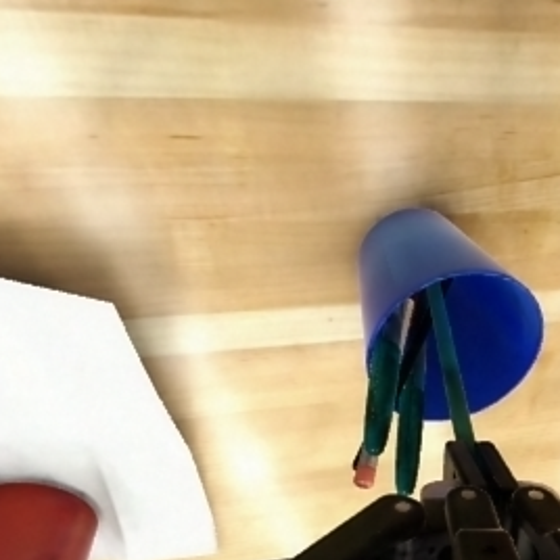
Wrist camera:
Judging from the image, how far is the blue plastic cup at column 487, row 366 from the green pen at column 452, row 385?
6.3cm
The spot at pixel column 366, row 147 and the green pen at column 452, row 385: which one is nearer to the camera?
The green pen at column 452, row 385
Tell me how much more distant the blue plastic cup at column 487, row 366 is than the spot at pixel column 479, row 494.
11.7cm
